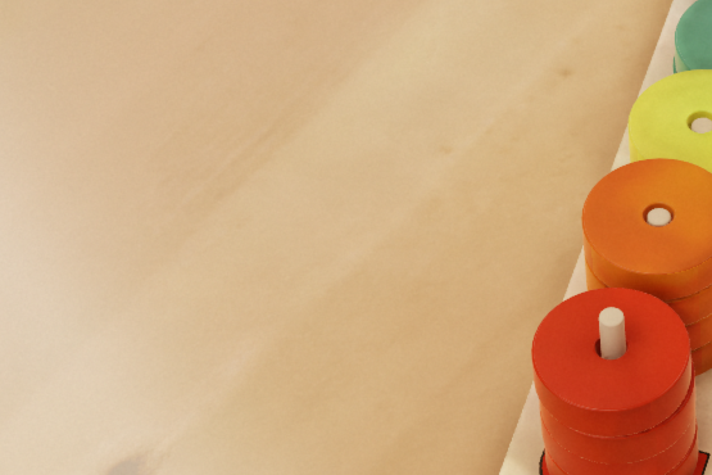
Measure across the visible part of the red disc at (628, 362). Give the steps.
Real size ≈ 3.7 cm
Endpoints: (532, 362), (691, 362)
Size in pixels = 691 - 532 = 159 px
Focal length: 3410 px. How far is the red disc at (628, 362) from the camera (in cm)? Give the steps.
Distance = focal length × real size / size in pixels = 3410 × 3.7 / 159 = 79.4 cm
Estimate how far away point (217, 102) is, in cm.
91.6
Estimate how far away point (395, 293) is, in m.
0.870
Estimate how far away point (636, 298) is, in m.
0.795
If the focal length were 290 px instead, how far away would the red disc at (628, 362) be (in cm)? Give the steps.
Distance = focal length × real size / size in pixels = 290 × 3.7 / 159 = 6.7 cm
